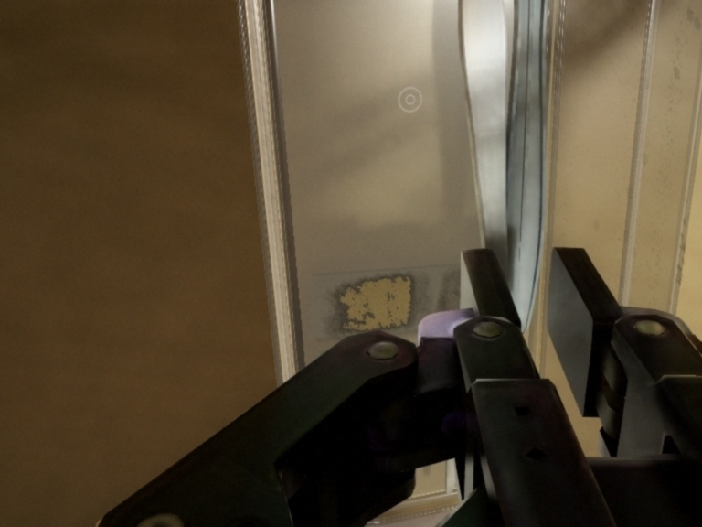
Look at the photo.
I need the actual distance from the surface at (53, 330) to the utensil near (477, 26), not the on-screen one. 12.1cm
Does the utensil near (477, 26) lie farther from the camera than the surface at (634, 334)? yep
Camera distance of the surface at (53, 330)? 17.9cm
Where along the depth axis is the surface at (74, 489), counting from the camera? 19.6cm
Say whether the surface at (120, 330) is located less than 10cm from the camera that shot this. nope
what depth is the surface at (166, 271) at 17.9cm
